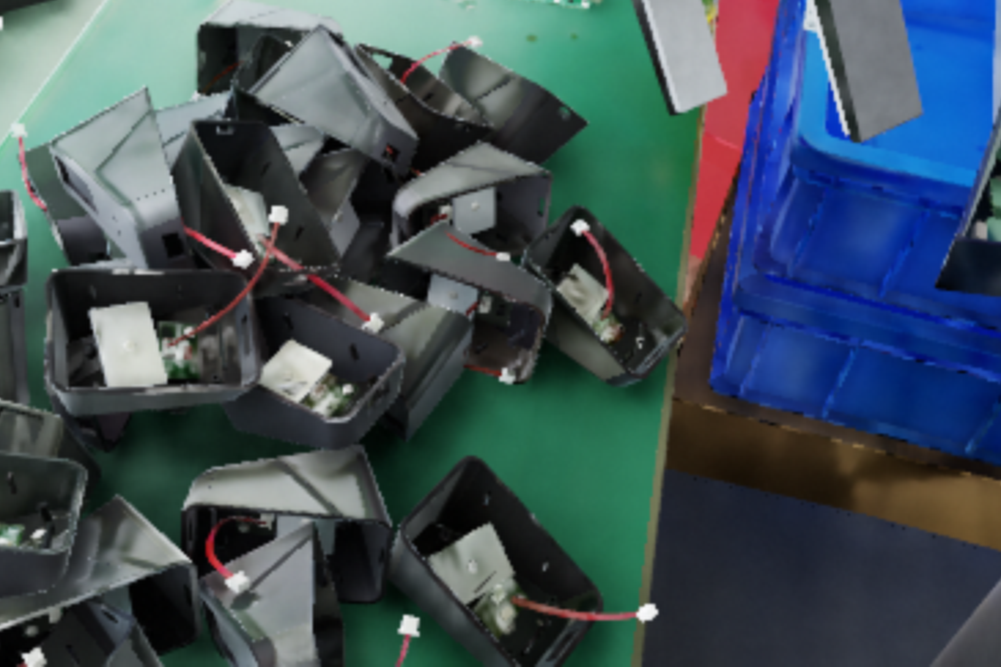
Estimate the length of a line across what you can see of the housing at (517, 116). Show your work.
Physical span ≈ 6.5 cm
Edge pixels: (438, 74), (566, 142)
Span in the image = √((566 - 438)² + (142 - 74)²) = 145 px
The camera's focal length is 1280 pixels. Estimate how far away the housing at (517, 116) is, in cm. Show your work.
Distance = focal length × physical span / span in the image = 1280 × 6.5 / 145 = 57.4 cm
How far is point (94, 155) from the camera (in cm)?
44.5
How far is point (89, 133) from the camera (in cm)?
45.3
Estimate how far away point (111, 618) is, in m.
0.368
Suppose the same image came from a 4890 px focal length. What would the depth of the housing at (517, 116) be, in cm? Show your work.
Distance = focal length × physical span / span in the image = 4890 × 6.5 / 145 = 219.2 cm
